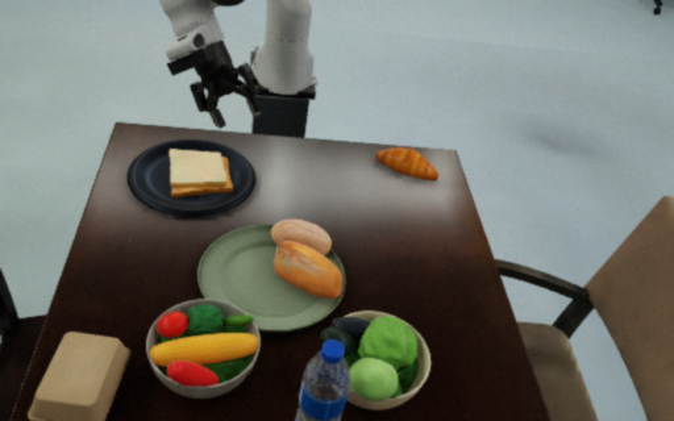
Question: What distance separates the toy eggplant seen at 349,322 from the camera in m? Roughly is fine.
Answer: 1.0

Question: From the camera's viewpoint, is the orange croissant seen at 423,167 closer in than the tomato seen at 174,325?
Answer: no

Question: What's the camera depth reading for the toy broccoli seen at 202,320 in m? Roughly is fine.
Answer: 1.0

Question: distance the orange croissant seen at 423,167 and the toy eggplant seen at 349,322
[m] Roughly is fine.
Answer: 0.6

